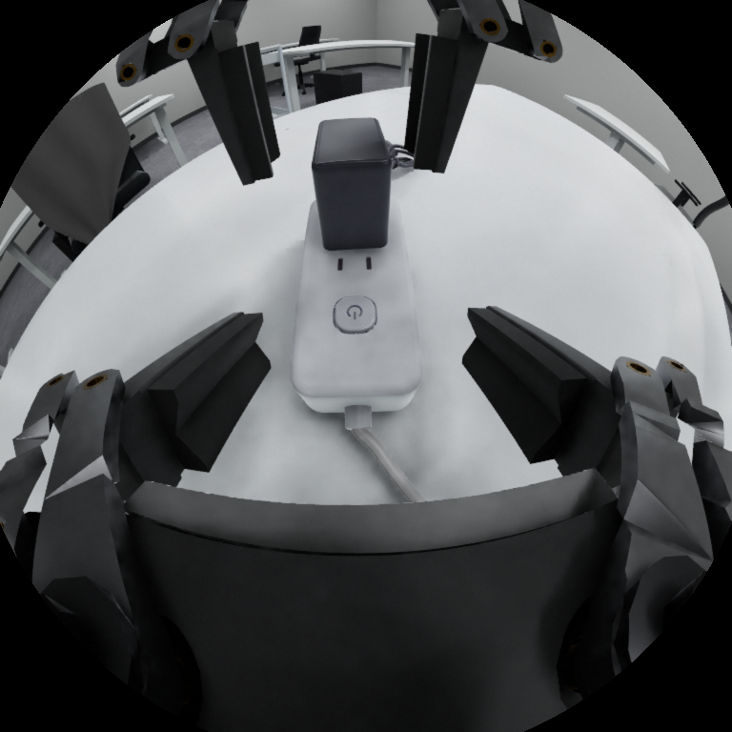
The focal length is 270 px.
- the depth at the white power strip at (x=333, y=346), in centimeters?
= 10.3
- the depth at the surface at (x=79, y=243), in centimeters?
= 56.4
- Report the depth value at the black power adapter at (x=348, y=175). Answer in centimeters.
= 8.2
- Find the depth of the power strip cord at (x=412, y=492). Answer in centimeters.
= 10.2
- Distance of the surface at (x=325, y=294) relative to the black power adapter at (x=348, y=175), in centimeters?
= 4.9
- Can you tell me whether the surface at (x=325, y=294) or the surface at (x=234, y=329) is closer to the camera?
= surface at (x=234, y=329)
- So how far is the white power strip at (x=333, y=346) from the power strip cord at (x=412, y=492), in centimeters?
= 6.6
